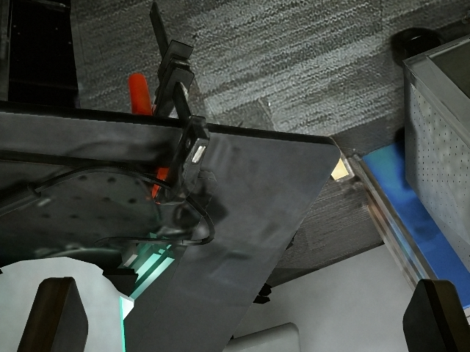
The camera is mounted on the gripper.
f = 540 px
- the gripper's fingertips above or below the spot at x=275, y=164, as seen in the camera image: below
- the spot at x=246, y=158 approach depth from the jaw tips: 318 mm
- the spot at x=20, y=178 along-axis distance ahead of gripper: 246 mm
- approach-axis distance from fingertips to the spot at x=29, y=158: 253 mm
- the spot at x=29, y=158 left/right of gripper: left
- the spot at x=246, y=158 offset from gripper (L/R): 9 mm right
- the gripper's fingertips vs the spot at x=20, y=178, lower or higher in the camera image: lower
